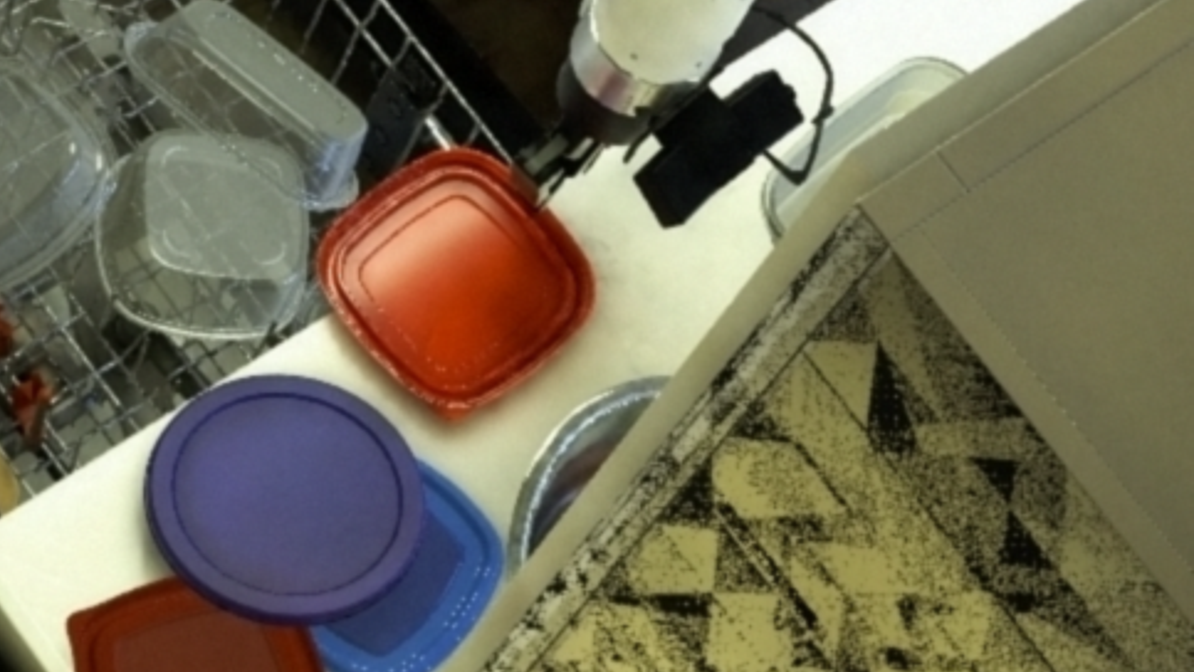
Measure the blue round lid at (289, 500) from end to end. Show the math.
Real span ≈ 18.9 cm
Opposite edges: (143, 500), (425, 500)
Apparent span = 425 - 143 = 282 px
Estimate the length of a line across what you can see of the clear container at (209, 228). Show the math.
Real span ≈ 14.4 cm
Opposite edges: (166, 333), (237, 163)
Apparent span = sqrt((237 - 166)^2 + (333 - 163)^2) = 184 px
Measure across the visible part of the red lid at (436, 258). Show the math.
Real span ≈ 17.1 cm
Opposite edges: (370, 192), (543, 365)
Apparent span = sqrt((543 - 370)^2 + (365 - 192)^2) = 245 px
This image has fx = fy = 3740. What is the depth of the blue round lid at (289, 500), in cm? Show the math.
Depth = focal length * real span / apparent span = 3740 * 18.9 / 282 = 250.7 cm
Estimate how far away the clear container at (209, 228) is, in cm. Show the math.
Depth = focal length * real span / apparent span = 3740 * 14.4 / 184 = 292.7 cm
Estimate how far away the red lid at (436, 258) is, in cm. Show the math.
Depth = focal length * real span / apparent span = 3740 * 17.1 / 245 = 261.0 cm
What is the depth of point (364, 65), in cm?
372.7
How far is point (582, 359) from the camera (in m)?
2.614
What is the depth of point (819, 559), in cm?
146.0
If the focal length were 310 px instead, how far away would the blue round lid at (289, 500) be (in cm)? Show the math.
Depth = focal length * real span / apparent span = 310 * 18.9 / 282 = 20.8 cm
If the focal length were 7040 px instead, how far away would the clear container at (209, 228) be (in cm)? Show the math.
Depth = focal length * real span / apparent span = 7040 * 14.4 / 184 = 551.0 cm
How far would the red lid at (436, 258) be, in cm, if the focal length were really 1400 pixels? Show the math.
Depth = focal length * real span / apparent span = 1400 * 17.1 / 245 = 97.7 cm
